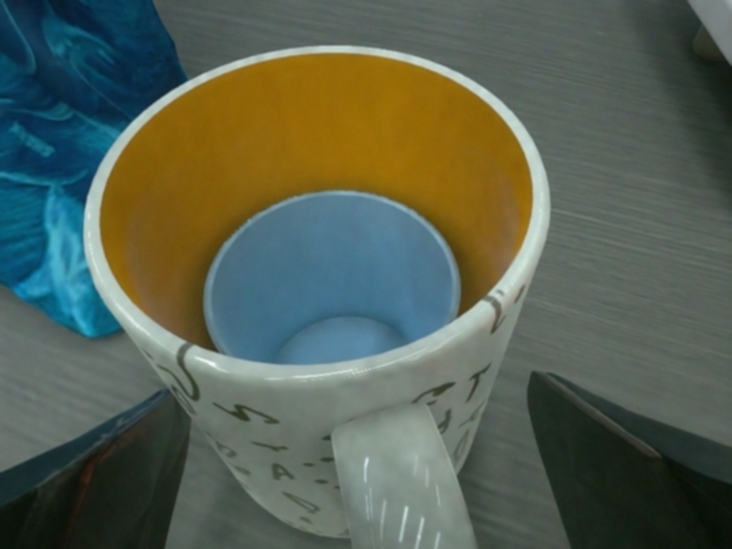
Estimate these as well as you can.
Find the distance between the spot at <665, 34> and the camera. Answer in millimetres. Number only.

343

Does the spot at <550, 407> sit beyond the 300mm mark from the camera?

no

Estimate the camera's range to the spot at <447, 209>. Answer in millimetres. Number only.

153

